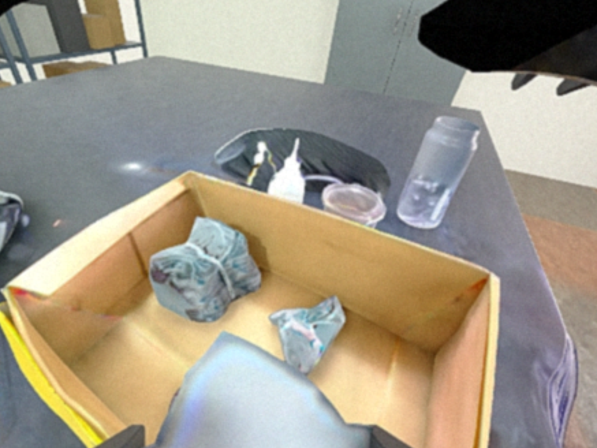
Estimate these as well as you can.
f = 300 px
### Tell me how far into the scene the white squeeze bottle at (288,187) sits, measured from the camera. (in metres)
0.424

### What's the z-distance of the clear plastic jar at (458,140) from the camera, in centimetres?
46.2

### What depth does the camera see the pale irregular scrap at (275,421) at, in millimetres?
83

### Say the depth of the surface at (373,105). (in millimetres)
1120

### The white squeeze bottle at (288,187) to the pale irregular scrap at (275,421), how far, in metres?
0.358

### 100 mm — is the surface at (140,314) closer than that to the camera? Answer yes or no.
no

